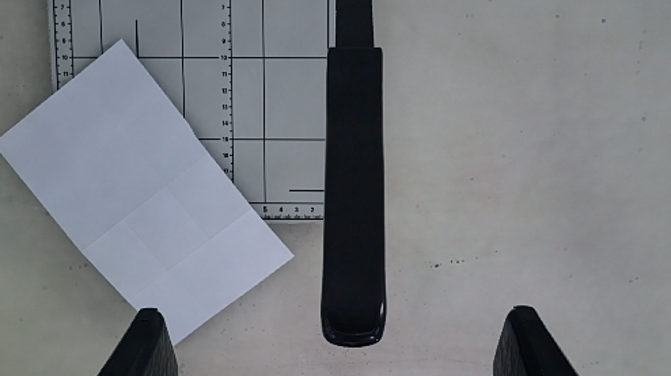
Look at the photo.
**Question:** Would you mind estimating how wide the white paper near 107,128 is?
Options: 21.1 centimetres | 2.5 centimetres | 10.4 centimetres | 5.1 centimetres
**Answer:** 10.4 centimetres

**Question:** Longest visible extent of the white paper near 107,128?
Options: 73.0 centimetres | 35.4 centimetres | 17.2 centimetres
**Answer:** 17.2 centimetres

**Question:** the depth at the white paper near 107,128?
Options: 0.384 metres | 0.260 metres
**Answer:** 0.384 metres

